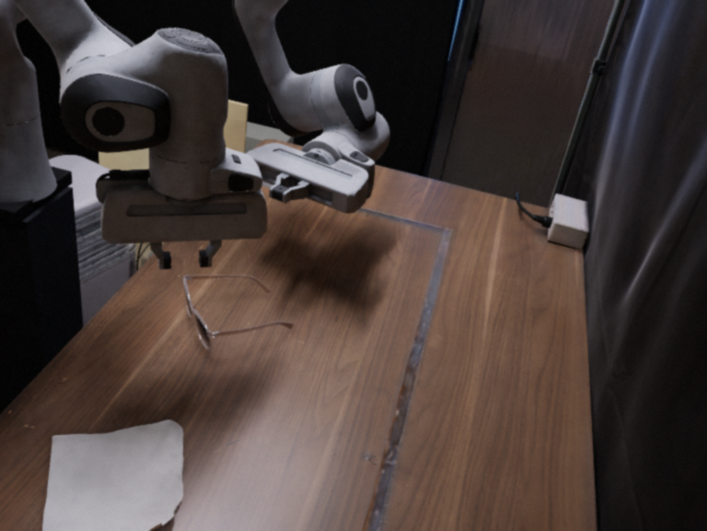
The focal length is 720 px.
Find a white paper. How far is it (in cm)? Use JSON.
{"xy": [116, 499], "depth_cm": 80.2}
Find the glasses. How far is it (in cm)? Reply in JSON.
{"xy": [207, 334], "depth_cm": 99.5}
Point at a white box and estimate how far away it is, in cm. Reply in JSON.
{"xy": [573, 230], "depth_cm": 141.7}
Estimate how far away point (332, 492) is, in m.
0.856
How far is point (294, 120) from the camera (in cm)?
119.7
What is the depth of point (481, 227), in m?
1.456
